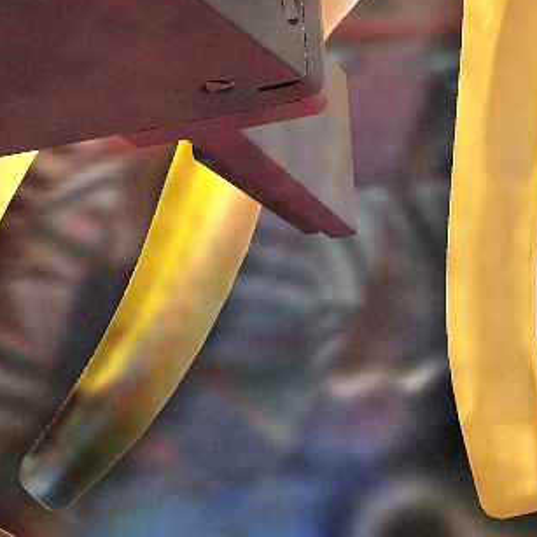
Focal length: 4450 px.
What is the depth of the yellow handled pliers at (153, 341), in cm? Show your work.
True span ≈ 1.4 cm
Edges: (111, 321), (192, 361)
Apparent span = √((192 - 111)² + (361 - 321)²) = 90 px
Depth = focal length · true span / apparent span = 4450 · 1.4 / 90 = 69.2 cm
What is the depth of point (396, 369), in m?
0.719
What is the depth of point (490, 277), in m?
0.709
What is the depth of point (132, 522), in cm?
71.1
